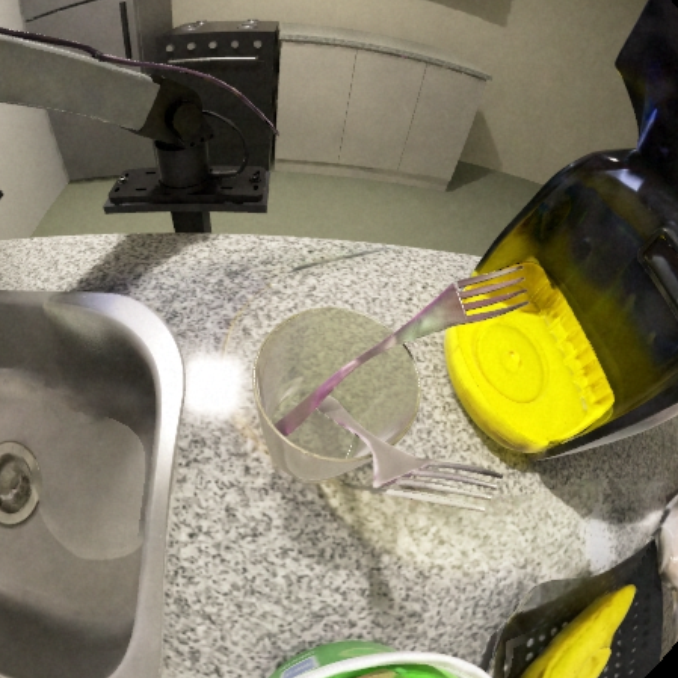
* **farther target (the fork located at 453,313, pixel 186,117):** Pixel 186,117
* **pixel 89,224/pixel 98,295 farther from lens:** Pixel 89,224
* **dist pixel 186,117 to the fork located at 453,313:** 300 mm
